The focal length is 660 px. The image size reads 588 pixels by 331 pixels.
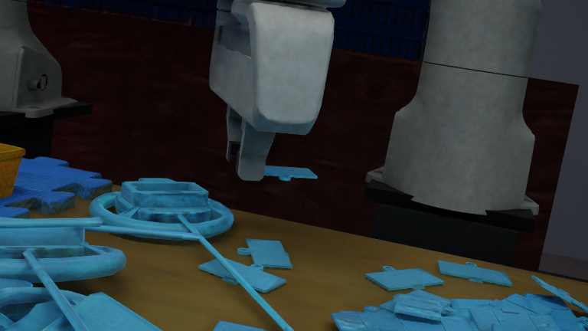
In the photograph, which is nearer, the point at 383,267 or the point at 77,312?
the point at 77,312

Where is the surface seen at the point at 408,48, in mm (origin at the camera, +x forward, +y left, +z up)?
(2131, -369, 377)

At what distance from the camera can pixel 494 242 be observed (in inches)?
25.78

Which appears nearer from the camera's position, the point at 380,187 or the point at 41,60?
the point at 380,187

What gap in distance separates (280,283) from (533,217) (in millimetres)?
345

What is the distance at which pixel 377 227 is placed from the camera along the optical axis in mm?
682

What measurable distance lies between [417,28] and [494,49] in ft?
4.968

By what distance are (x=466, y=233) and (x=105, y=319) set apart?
1.575ft

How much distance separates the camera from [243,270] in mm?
431

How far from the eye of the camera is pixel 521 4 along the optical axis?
0.637m

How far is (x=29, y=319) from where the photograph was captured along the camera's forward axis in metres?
0.243

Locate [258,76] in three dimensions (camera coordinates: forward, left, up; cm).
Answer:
(37.0, 2.0, 5.0)

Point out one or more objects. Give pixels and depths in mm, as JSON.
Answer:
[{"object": "light blue flat plate", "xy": [566, 297], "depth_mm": 425}, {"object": "light blue cover plate", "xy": [475, 271], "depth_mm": 496}, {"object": "light blue steering wheel", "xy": [188, 198], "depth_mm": 498}]

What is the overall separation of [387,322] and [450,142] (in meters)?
0.336

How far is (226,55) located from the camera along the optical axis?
0.484 metres

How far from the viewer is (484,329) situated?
14.91 inches

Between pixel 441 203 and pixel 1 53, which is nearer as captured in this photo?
pixel 441 203

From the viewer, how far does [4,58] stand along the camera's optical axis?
31.79 inches
